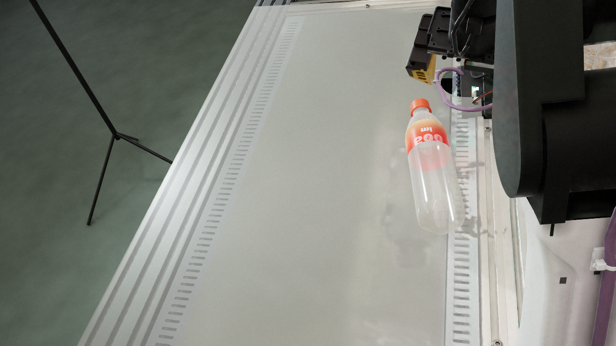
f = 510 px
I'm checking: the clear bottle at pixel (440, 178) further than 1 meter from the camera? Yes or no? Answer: No.
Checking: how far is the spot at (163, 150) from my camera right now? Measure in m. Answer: 2.15
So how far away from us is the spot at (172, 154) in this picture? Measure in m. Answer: 2.12
